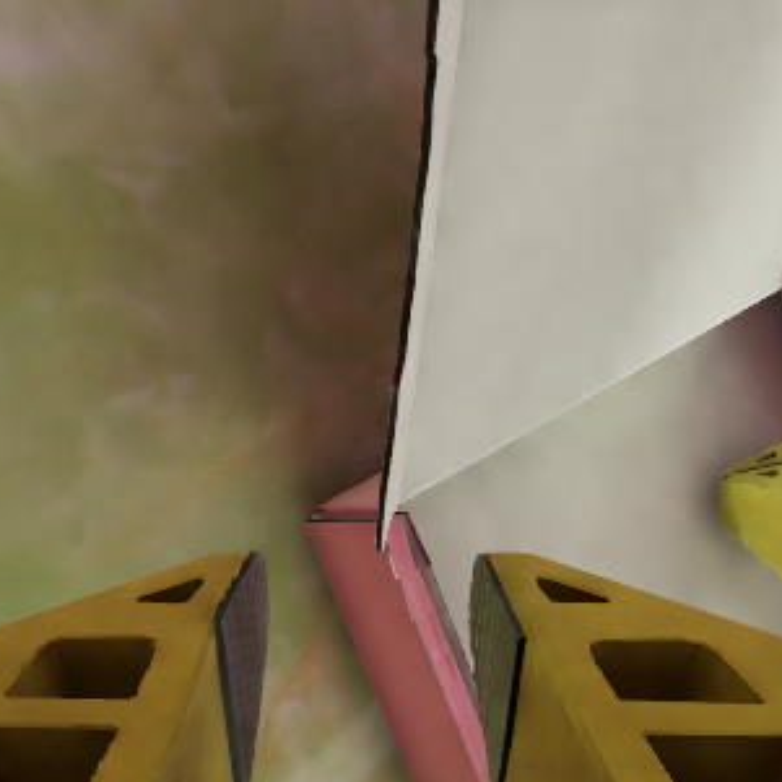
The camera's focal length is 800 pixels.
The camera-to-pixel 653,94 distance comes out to thirteen centimetres.
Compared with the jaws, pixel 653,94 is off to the right.
